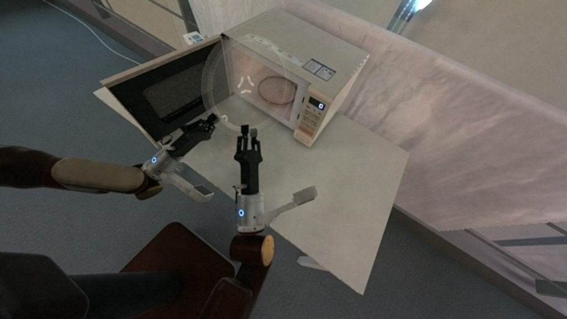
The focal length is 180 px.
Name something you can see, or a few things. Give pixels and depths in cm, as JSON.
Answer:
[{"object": "glass turntable", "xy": [239, 79], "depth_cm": 41.7}]

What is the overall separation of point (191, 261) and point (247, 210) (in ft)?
2.546

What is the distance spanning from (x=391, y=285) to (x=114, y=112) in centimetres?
256.2

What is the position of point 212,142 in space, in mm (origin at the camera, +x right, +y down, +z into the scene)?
(-271, -65, 678)

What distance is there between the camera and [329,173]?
68.3 centimetres

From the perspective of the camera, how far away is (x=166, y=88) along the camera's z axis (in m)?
0.557

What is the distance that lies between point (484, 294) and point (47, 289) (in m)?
2.165

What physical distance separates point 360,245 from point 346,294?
83.3 centimetres

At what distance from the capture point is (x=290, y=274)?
3.762 feet

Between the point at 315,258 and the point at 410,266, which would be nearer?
the point at 315,258

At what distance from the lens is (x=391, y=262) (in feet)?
4.147

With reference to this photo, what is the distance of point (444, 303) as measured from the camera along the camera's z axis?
3.891ft

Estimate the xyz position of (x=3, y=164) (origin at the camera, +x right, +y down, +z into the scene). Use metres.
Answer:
(-0.592, 0.011, 0.372)

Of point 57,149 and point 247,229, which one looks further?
point 57,149

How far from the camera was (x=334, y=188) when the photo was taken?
2.148 feet

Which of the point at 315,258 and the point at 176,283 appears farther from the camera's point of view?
the point at 176,283

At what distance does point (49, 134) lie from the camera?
1374 mm

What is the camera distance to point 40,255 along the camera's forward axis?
13.08 inches
